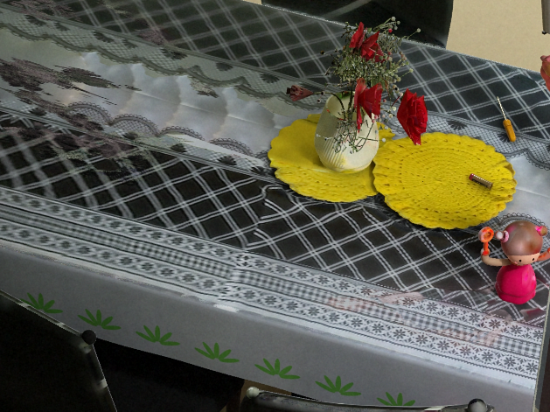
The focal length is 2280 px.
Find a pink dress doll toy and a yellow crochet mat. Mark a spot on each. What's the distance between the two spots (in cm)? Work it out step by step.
Pink dress doll toy: at (510, 280), depth ≈ 421.9 cm
Yellow crochet mat: at (448, 164), depth ≈ 451.6 cm
Difference across the image ≈ 23.7 cm
Depth difference = 451.6 − 421.9 = 29.7 cm
Straight-line distance = √(difference across the image² + depth difference²) = √(23.7² + 29.7²) = 38.0 cm
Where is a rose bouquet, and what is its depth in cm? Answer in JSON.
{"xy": [411, 110], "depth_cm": 436.5}
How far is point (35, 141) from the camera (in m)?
4.534
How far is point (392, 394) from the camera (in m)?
4.201
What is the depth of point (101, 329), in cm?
435.2
